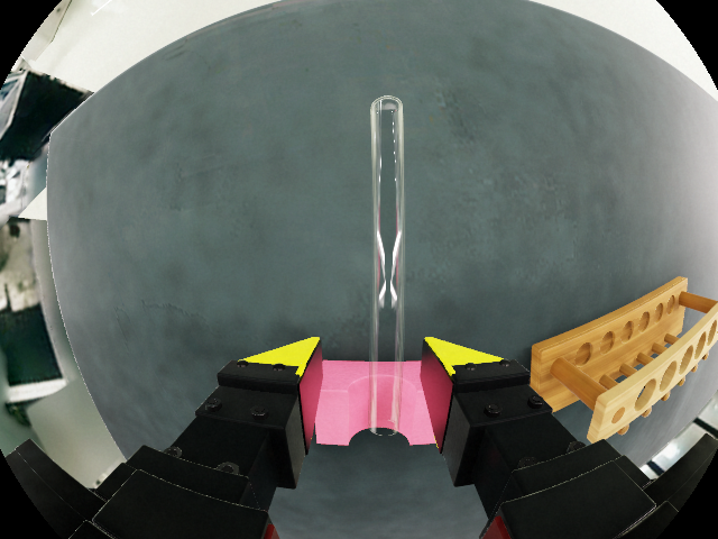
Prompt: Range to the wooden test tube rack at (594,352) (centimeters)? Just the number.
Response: 15.9

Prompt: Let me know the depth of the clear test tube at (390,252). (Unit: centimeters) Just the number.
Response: 13.7

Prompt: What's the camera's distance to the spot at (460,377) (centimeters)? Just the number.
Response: 6.4

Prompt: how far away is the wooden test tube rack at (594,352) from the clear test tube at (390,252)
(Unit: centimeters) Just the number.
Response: 19.1

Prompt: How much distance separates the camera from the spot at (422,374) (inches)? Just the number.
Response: 4.0

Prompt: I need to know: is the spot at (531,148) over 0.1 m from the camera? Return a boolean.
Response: True

